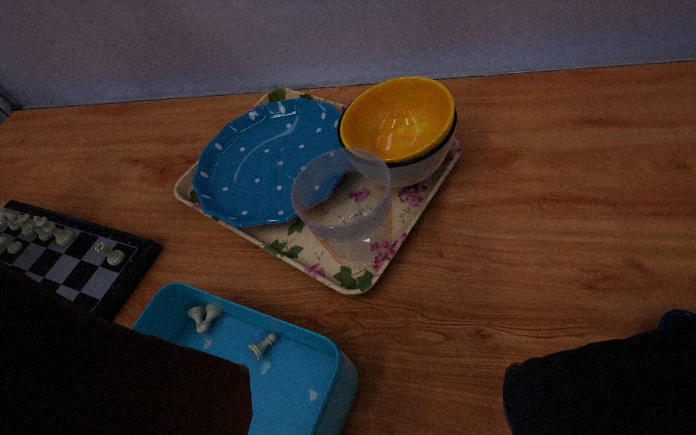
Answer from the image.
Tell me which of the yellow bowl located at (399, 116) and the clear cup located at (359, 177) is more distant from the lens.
the yellow bowl
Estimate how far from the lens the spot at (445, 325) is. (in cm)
33.3 centimetres
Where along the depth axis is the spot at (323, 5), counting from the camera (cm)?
50.4 centimetres
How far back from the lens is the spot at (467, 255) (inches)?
14.4 inches
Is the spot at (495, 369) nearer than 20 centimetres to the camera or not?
no
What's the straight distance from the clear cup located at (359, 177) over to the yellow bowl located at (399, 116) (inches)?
4.2 inches
